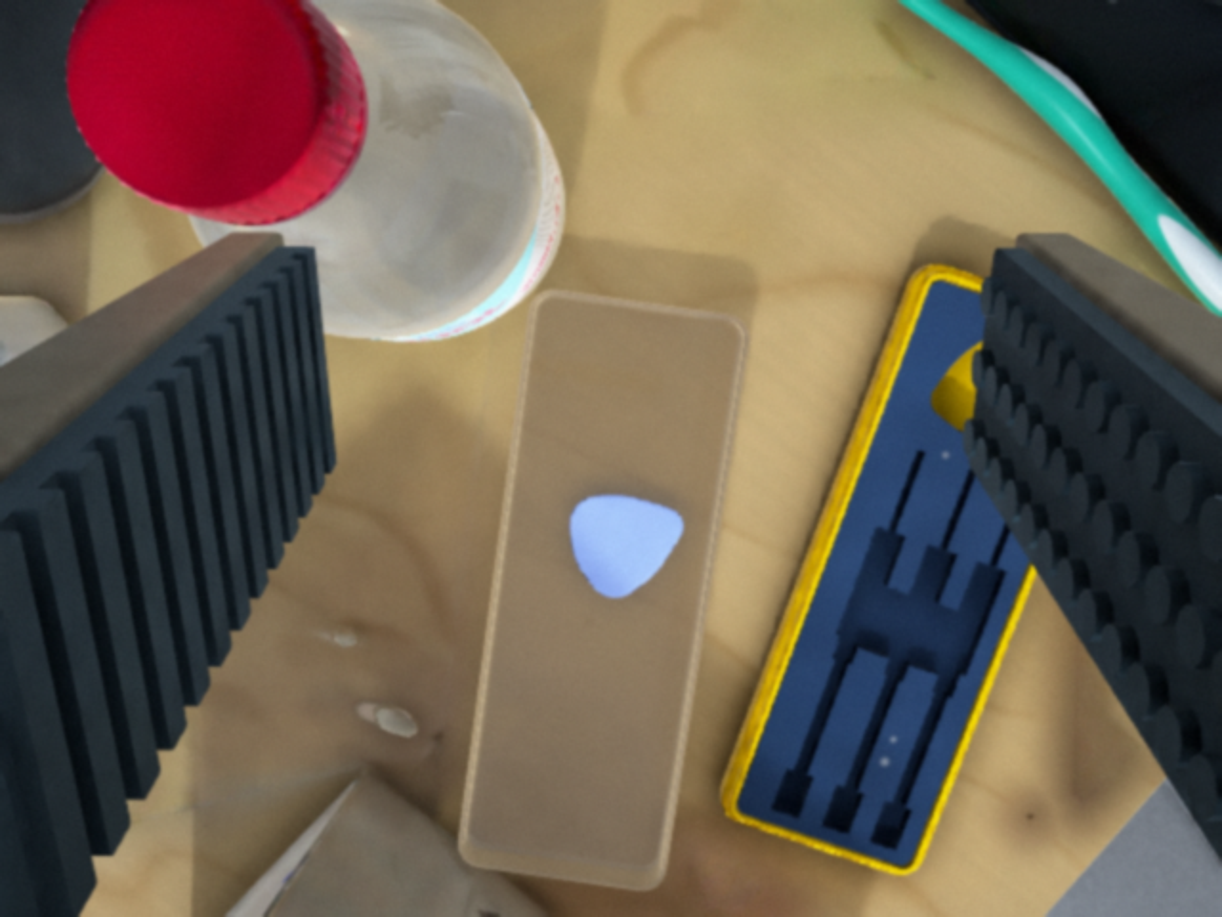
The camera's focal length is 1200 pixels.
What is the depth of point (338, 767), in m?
0.357
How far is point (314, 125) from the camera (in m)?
0.142
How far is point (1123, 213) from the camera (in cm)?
33.1
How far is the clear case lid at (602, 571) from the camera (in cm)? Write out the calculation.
True size ≈ 17.2 cm
Opposite edges: (558, 878), (642, 302)
Apparent size = √((642 - 558)² + (878 - 302)²) = 582 px
Distance = focal length · true size / apparent size = 1200 · 17.2 / 582 = 35.5 cm
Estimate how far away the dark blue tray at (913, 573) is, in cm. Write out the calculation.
True size ≈ 5.3 cm
Opposite edges: (832, 542), (1009, 609)
Apparent size = √((1009 - 832)² + (609 - 542)²) = 189 px
Distance = focal length · true size / apparent size = 1200 · 5.3 / 189 = 33.7 cm
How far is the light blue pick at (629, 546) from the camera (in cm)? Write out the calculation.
True size ≈ 2.9 cm
Opposite edges: (572, 546), (674, 546)
Apparent size = 674 - 572 = 102 px
Distance = focal length · true size / apparent size = 1200 · 2.9 / 102 = 34.1 cm
